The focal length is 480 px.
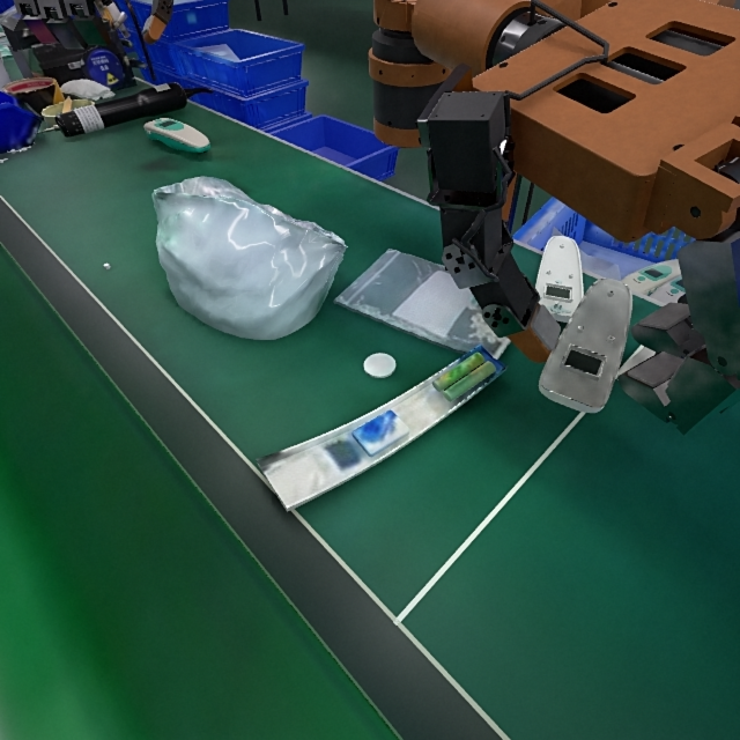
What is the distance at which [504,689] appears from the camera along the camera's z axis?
0.231 m

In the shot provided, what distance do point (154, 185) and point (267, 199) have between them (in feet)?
0.539

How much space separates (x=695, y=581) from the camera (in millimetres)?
263

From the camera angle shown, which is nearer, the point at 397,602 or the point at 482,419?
the point at 397,602

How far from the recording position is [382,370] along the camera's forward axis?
0.378 m

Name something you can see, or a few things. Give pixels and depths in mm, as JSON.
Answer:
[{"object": "long white strip", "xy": [471, 375], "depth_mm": 354}, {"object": "black electric screwdriver", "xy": [162, 100], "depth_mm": 788}, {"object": "white disc", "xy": [375, 364], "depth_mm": 383}, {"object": "translucent plastic bag", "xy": [242, 279], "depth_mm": 391}]

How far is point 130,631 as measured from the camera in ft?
0.843

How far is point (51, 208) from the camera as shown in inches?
23.28

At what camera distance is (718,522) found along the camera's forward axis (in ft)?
0.939

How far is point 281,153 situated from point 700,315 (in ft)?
2.046

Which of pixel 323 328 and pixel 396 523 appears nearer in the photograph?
pixel 396 523

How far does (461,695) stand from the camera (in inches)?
9.06

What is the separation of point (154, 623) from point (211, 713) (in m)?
0.057

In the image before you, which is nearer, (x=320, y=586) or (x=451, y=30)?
(x=320, y=586)

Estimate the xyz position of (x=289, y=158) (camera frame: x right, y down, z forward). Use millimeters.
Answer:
(-113, -298, 673)

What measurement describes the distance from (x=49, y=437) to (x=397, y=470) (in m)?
0.256

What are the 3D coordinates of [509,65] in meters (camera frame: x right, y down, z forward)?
(0.075, -0.165, 0.258)

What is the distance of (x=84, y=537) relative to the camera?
29.5 cm
